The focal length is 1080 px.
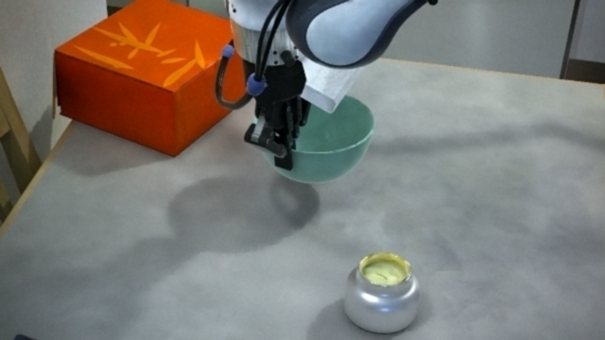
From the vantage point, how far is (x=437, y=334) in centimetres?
118.8

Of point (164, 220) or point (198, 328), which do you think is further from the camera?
point (164, 220)

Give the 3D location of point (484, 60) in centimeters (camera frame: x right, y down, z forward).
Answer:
(53.3, -32.0, 317.7)

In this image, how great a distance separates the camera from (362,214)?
4.473ft

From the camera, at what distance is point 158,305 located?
1.21m

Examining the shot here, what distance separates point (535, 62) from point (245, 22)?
2162mm

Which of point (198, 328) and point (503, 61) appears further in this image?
point (503, 61)

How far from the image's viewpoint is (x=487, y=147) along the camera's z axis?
150.4 cm

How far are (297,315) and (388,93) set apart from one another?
0.51m

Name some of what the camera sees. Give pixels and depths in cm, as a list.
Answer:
- orange box (125, 60): 145.1 cm
- silver container (388, 277): 119.2 cm

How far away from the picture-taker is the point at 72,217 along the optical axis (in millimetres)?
1332

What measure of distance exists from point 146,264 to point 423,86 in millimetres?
573

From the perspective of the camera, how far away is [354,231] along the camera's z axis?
1334 millimetres

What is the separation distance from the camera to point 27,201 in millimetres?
1355

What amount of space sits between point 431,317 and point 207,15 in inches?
23.68

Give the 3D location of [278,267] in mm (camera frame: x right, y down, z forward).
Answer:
(-28, 115, 1271)

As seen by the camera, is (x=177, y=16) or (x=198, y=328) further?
(x=177, y=16)

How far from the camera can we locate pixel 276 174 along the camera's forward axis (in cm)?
142.9
